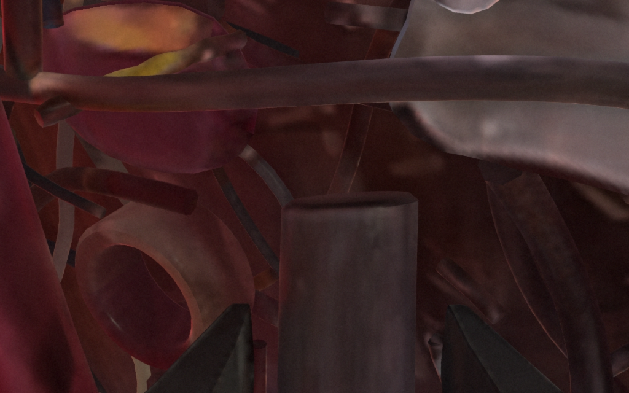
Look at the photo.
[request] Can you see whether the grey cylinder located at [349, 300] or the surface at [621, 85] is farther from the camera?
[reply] Farther: the grey cylinder located at [349, 300]
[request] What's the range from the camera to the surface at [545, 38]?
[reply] Its depth is about 8.1 cm.
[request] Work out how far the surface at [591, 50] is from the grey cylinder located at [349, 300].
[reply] Best guess: 4.6 cm.
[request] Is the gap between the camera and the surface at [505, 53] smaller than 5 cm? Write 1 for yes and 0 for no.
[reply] 0
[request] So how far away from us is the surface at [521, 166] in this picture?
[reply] Roughly 8.4 cm.
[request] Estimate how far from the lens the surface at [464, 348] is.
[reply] 9.7 cm or so.
